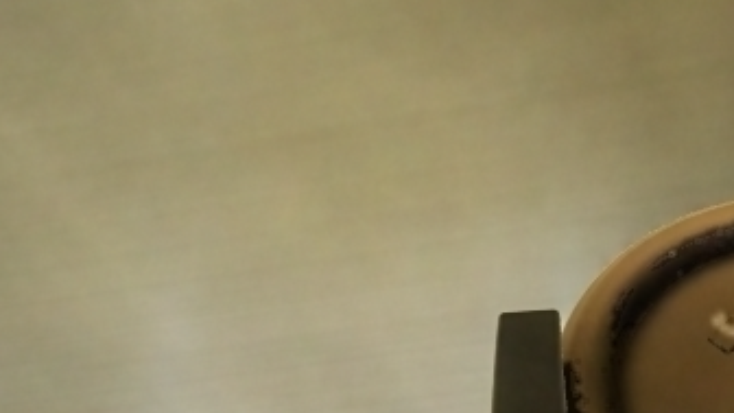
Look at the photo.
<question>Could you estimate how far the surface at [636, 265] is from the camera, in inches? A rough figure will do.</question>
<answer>7</answer>
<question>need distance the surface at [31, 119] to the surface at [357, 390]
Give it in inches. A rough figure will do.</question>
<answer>4</answer>
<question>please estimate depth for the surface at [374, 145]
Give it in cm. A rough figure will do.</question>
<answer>20</answer>
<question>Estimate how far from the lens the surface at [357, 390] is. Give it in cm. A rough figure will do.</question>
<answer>26</answer>
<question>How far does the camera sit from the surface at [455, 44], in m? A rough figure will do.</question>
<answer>0.18</answer>
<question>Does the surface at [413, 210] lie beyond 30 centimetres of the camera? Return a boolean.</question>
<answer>false</answer>
